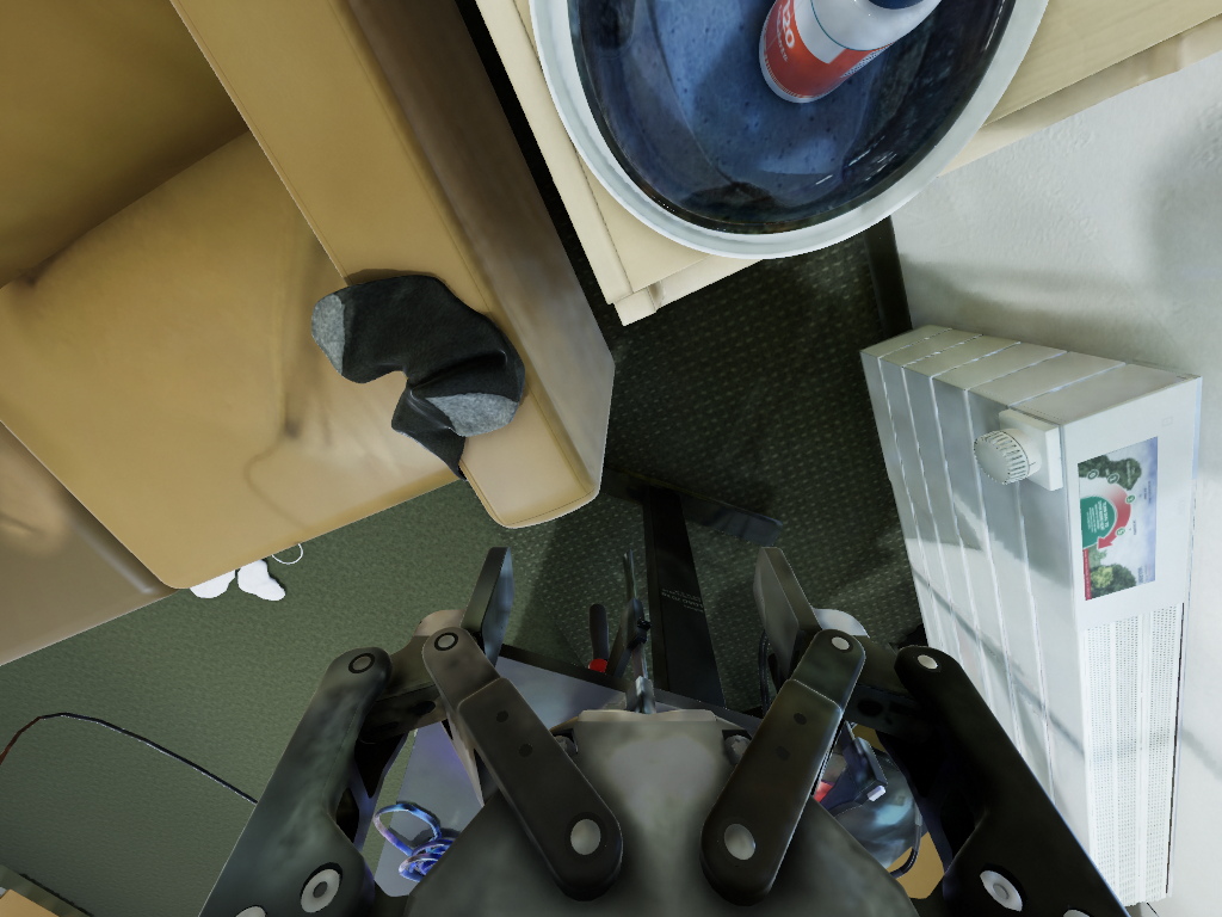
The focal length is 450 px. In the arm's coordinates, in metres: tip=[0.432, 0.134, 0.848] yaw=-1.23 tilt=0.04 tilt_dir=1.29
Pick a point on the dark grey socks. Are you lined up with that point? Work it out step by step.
Dark grey socks: at (443, 352)
Spot straight below the gripper: (629, 306)
Offset right in the picture ≈ -0.142 m
Offset up in the picture ≈ 0.034 m, after correcting for the viewing angle (in raw pixels, the point is below the landing spot)
Picture right, in the arm's axes = (cos(yaw), sin(yaw)) = (cos(-1.23), sin(-1.23)) = (0.334, -0.942)
Picture up, in the arm's axes = (-sin(yaw), cos(yaw)) = (0.942, 0.334)
Move = offset right × picture right + offset up × picture up = -0.142 × (0.334, -0.942) + 0.034 × (0.942, 0.334) = (-0.015, 0.145) m
Target = tip + move = (0.432, 0.134) + (-0.015, 0.145) = (0.417, 0.279) m
Distance to move = √((-0.015)² + 0.145²) = 0.146 m
Lined up (within 0.02 m)? 0.146 ≥ 0.02, so no
